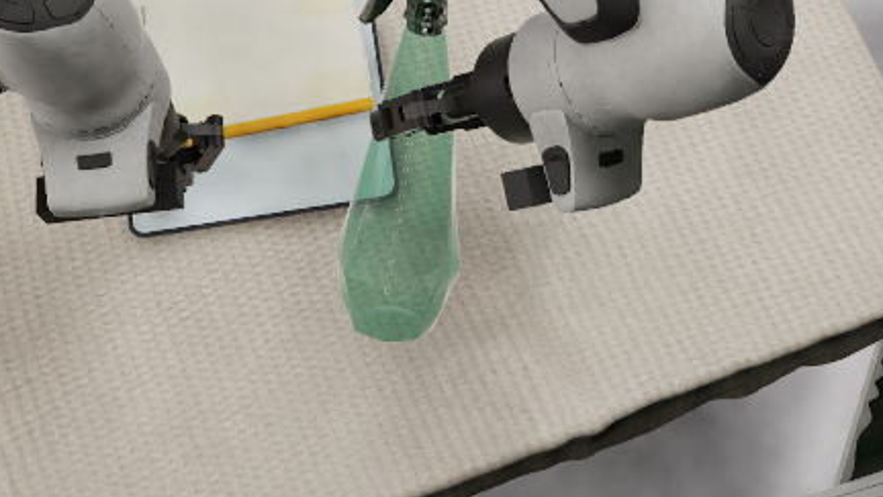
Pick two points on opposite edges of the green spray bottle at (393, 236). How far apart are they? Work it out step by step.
Actual span ≈ 8.9 cm
Opposite edges: (339, 236), (457, 236)
Apparent span = 457 - 339 = 118 px
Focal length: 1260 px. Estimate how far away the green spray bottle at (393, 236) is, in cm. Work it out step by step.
Distance from the camera = focal length * actual span / apparent span = 1260 * 8.9 / 118 = 95.0 cm
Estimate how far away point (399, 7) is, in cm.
116.9
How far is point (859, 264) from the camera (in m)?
1.122
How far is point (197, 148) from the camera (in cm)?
97.8
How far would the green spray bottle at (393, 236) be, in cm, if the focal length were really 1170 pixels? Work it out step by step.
Distance from the camera = focal length * actual span / apparent span = 1170 * 8.9 / 118 = 88.2 cm
